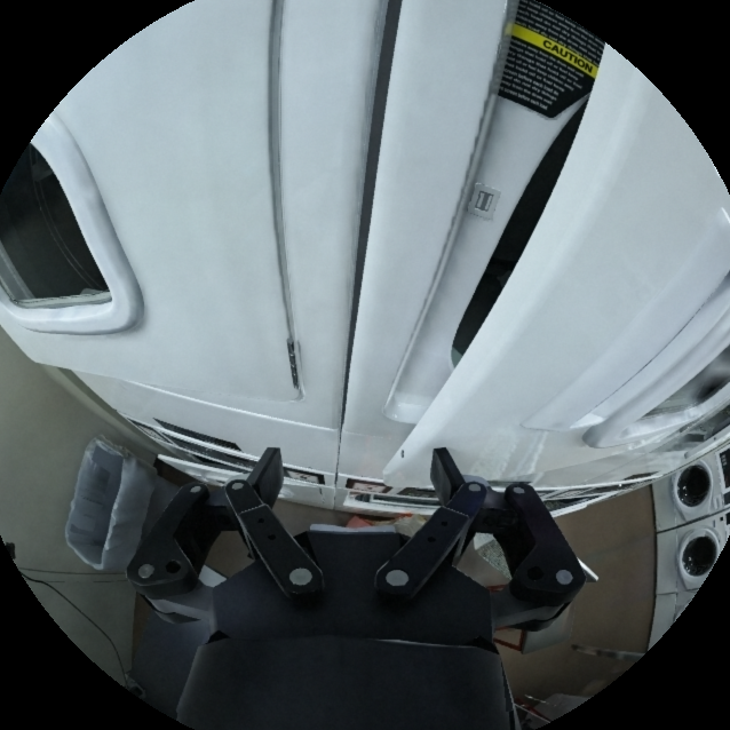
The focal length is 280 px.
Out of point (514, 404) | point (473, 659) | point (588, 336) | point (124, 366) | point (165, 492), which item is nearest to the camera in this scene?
point (473, 659)

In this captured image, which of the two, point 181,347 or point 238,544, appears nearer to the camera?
point 181,347

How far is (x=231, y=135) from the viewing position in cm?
8.7

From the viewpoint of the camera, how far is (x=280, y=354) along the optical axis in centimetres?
22.5

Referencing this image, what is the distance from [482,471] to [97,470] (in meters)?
1.497

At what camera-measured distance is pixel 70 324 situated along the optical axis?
0.170m

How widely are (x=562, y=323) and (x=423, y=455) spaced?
0.118 m

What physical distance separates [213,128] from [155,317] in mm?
164

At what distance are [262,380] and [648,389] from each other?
30.7cm

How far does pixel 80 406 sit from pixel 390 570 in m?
1.472

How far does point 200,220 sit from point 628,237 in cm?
18.2

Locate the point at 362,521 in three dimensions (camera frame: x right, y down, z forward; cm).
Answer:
(-1.5, 82.9, 131.5)

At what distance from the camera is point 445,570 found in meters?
0.065

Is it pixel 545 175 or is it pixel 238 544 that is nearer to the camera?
pixel 545 175

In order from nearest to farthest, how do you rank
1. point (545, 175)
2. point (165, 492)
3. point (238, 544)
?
1. point (545, 175)
2. point (165, 492)
3. point (238, 544)

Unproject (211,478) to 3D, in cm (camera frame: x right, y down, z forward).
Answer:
(-55.5, 41.1, 83.7)

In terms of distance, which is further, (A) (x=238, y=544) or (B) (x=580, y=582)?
(A) (x=238, y=544)

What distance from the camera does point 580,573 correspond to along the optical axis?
47 mm

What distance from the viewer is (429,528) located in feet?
0.250

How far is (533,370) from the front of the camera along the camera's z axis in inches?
3.24

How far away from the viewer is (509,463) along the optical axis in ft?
0.670

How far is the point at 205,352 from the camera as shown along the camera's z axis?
22.5 cm

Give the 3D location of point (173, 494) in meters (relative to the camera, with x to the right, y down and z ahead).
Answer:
(-1.018, 0.690, 1.115)
